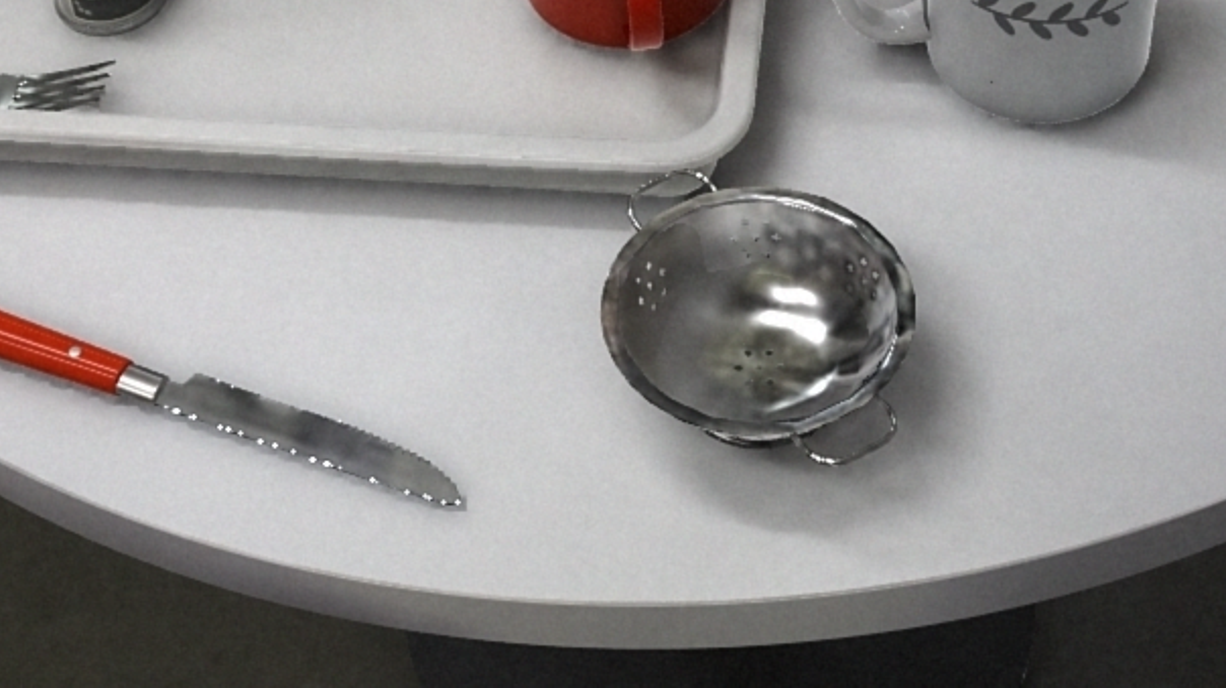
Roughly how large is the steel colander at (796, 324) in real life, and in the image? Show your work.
Physical span ≈ 10.1 cm
Edges: (603, 286), (909, 347)
Apparent span = √((909 - 603)² + (347 - 286)²) = 312 px
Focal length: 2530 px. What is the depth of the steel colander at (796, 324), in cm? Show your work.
Depth = focal length × physical span / apparent span = 2530 × 10.1 / 312 = 81.9 cm
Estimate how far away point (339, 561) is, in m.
0.811
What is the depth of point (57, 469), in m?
0.847
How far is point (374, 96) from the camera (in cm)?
94.4
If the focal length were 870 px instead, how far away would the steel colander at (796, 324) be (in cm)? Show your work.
Depth = focal length × physical span / apparent span = 870 × 10.1 / 312 = 28.2 cm
